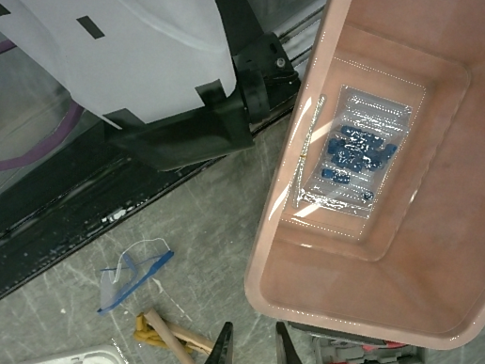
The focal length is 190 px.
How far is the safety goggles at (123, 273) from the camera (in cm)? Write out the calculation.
True size ≈ 13.0 cm
Edges: (100, 294), (164, 239)
Size in the image = √((164 - 100)² + (294 - 239)²) = 84 px
Depth = focal length × true size / size in the image = 190 × 13.0 / 84 = 29.4 cm
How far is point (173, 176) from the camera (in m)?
0.269
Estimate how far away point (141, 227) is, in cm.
28.8
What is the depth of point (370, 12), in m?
0.172
